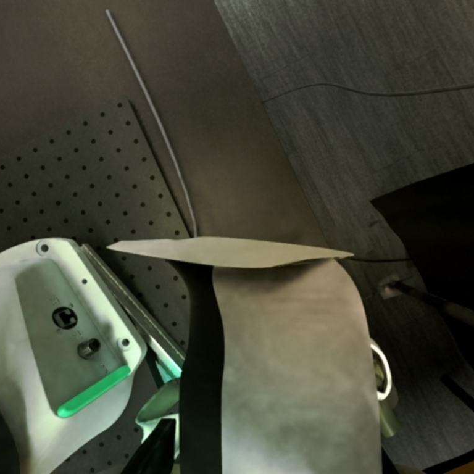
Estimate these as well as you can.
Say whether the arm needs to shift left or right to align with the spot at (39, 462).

left

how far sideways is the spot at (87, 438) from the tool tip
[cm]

left by 16.9 cm

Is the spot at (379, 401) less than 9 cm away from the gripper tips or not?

no

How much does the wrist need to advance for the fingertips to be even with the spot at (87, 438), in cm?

11.5 cm

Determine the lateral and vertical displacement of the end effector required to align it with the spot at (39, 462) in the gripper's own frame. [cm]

left by 16.5 cm / down by 5.9 cm

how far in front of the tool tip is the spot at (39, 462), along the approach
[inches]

2.3 in

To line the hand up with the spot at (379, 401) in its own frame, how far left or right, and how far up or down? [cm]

right by 12.9 cm / down by 6.5 cm

